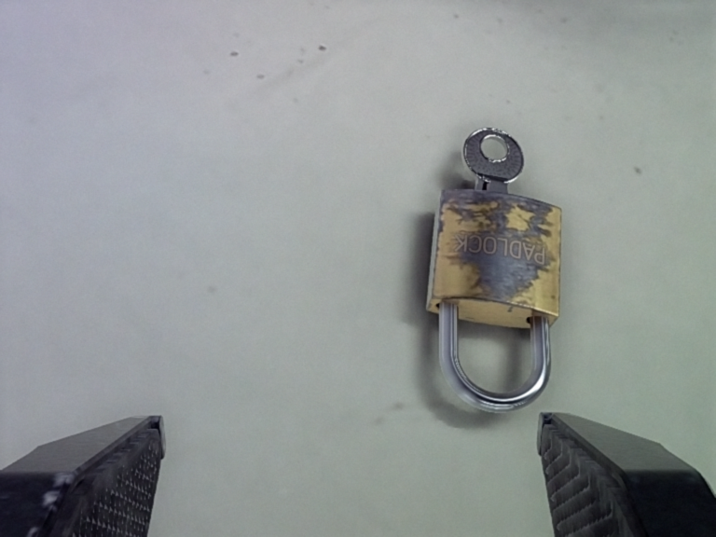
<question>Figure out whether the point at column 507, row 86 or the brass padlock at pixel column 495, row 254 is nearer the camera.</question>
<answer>That would be the brass padlock at pixel column 495, row 254.</answer>
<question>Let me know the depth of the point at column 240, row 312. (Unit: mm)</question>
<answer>Approximately 161 mm.</answer>
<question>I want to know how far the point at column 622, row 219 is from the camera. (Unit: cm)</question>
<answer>18.3 cm or so.</answer>
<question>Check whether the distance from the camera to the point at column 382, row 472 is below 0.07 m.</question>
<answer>nope</answer>
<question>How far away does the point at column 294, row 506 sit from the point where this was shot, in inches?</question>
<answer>That's 5.8 in.</answer>
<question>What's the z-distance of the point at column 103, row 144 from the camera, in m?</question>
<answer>It's roughly 0.171 m from the lens.</answer>
